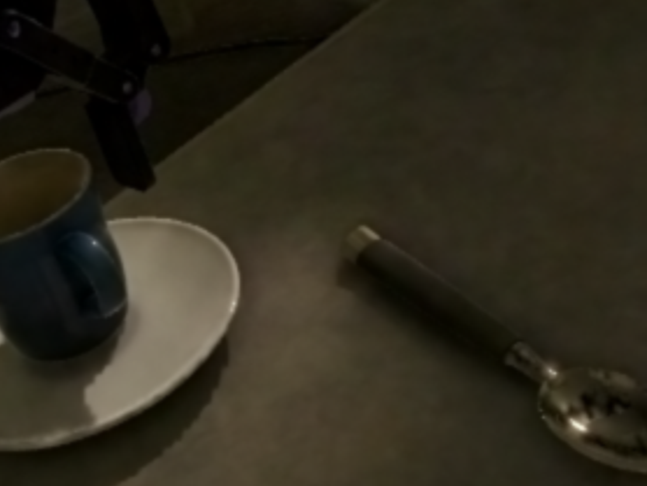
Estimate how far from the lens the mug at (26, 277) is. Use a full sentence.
The distance from the camera to the mug at (26, 277) is 14.1 inches.

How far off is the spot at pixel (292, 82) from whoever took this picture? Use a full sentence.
Measured from the camera, the spot at pixel (292, 82) is 22.2 inches away.

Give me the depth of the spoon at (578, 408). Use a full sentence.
The spoon at (578, 408) appears at a camera distance of 12.9 inches.

